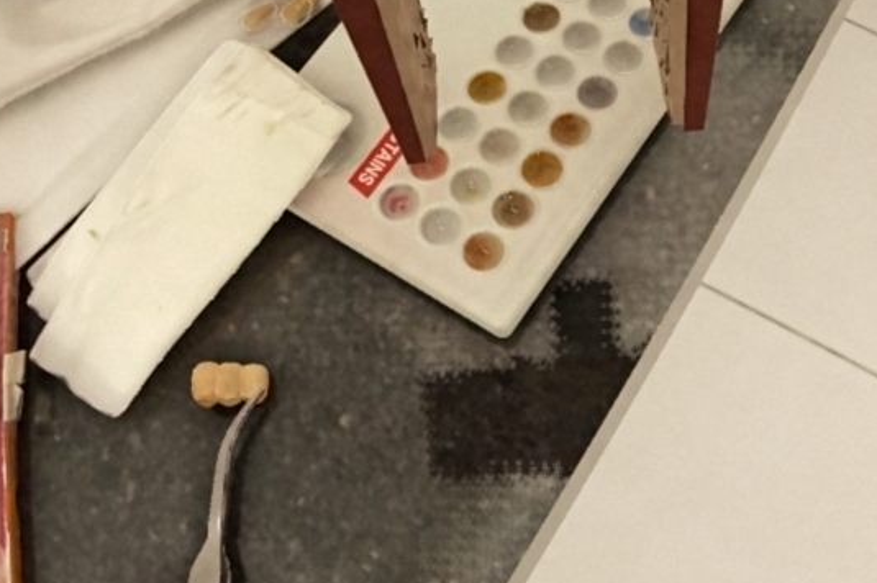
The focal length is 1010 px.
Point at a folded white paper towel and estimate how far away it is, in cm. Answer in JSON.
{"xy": [254, 169], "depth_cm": 26.0}
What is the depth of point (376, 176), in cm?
26.1
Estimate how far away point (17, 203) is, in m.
0.283
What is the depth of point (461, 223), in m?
0.254
